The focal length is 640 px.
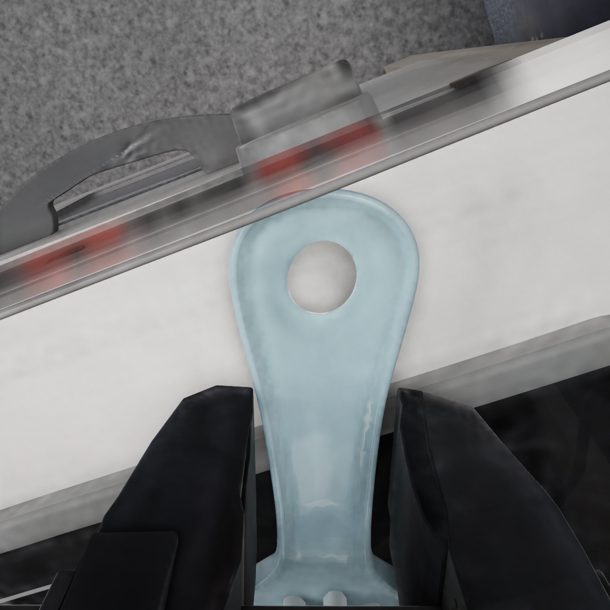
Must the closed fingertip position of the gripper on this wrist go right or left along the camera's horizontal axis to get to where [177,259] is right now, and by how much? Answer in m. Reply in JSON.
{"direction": "left", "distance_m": 0.027}

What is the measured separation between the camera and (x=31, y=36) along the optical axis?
2.318 ft

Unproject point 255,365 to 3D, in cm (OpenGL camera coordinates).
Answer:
(-0.8, -1.0, -10.3)

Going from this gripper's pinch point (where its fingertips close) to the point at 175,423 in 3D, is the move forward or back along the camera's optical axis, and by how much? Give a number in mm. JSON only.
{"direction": "back", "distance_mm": 17}

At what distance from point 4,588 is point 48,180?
0.172 m

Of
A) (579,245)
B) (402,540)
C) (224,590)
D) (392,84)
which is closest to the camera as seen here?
(224,590)

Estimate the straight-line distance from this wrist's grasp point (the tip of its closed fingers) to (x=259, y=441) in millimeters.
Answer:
22

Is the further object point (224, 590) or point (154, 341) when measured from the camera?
point (154, 341)

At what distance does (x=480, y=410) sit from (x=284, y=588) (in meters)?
0.050

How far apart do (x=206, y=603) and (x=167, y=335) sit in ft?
0.221

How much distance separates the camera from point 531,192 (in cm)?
11.3

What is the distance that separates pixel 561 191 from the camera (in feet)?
0.371

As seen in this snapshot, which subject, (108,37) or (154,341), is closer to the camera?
(154,341)

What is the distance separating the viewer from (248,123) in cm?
16.3

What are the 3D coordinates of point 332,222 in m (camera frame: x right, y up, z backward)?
(0.004, 0.012, -0.094)

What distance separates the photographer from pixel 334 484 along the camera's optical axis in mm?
107

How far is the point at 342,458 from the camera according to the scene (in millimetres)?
107

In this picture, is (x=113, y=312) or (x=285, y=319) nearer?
(x=285, y=319)

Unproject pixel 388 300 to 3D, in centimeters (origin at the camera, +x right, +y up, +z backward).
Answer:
(1.3, 0.1, -9.9)

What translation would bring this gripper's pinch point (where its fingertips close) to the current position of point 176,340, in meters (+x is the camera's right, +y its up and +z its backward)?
(-0.028, 0.017, -0.015)

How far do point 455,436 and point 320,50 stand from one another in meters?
0.679

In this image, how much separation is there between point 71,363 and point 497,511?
88 millimetres

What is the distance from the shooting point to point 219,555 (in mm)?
70

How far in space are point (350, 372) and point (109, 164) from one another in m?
0.192

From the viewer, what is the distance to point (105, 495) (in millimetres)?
135

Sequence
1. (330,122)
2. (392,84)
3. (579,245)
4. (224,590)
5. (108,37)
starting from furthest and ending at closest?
(108,37)
(392,84)
(330,122)
(579,245)
(224,590)

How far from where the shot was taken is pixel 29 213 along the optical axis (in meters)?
0.270
